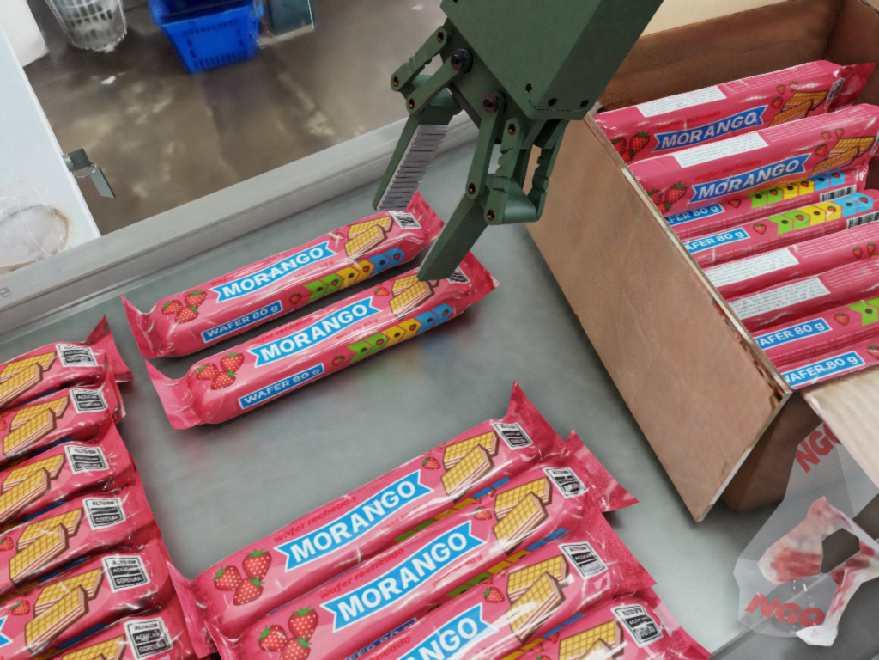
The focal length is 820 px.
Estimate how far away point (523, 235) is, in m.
0.640
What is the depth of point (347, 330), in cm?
55.1
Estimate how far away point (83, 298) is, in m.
0.607
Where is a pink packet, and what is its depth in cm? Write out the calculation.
Location: (669, 180)
Edge pixels: (752, 131), (767, 189)
Size in the image = √((767 - 752)² + (189 - 131)²) = 60 px
Physical size ≈ 4.4 cm
Distance from the camera = focal length · physical size / size in the image = 820 · 4.4 / 60 = 60.1 cm
